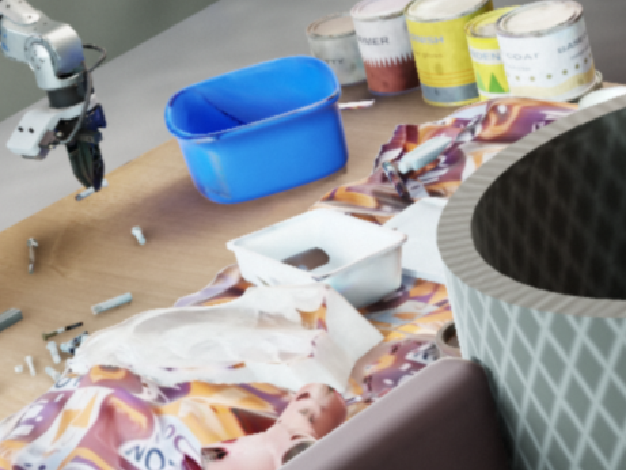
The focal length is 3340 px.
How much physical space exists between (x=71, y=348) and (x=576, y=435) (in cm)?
103.7

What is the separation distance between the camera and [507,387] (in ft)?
9.056

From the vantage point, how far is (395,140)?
3884 mm

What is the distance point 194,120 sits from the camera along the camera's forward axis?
13.247 ft

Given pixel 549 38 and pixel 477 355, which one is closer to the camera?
pixel 477 355

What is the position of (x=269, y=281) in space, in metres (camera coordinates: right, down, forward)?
(-0.047, 0.051, 3.613)

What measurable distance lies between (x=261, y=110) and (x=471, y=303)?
1.333 metres

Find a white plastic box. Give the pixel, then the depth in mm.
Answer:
[375, 273], 3544 mm

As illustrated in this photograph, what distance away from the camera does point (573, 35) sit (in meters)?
3.844

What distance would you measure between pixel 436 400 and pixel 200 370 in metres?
0.719

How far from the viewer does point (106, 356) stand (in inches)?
137.07

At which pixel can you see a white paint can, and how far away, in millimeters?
[528,76], 3854 millimeters

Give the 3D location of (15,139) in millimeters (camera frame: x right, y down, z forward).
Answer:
(-347, -112, 3900)

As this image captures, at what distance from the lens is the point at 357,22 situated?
4.119 meters

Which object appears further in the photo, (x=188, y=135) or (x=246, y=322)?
(x=188, y=135)

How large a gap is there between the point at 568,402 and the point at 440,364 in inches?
5.38

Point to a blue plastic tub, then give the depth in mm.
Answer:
(245, 132), 3864 mm

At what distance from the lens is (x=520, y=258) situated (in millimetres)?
2988

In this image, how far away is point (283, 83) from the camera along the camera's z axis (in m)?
4.054

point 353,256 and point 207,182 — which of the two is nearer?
point 353,256

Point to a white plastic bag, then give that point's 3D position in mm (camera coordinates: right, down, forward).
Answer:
[185, 345], at (-133, 115, 3471)
